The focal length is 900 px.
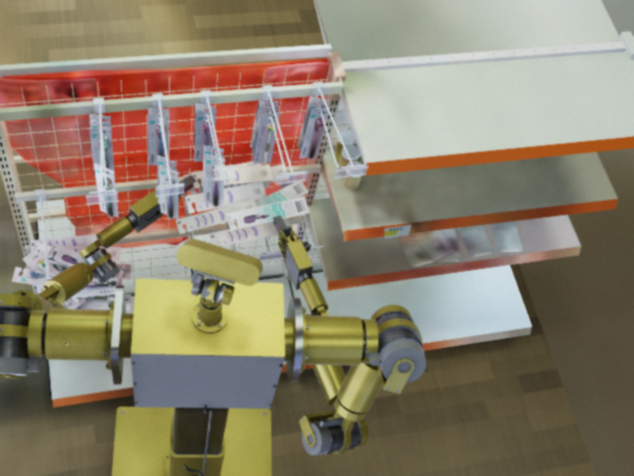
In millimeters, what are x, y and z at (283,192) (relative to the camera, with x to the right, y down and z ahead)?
(-97, -131, 2612)

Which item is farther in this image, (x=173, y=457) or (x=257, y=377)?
(x=173, y=457)

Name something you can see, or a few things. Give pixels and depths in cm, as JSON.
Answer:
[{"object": "flat bag", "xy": [436, 243], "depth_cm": 292.4}, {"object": "slim pack", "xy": [232, 193], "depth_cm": 258.5}]

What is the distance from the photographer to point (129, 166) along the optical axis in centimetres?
267.5

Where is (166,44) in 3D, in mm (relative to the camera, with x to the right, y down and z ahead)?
(-679, -876, 4055)

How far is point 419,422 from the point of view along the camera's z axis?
3.32 meters

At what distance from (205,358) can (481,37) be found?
136.2 cm

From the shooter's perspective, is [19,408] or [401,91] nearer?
[401,91]

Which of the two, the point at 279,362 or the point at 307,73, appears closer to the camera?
the point at 279,362

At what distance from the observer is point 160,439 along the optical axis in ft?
9.41

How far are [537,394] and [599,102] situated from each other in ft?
4.47

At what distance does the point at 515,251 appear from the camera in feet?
9.73

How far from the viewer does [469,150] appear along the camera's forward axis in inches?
92.23

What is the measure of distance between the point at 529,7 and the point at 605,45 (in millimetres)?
250

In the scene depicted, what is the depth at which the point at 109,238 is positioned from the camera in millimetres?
2394

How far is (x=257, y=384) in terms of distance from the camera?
6.111 ft

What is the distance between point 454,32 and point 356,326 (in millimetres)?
1102

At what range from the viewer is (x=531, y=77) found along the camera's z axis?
2516mm
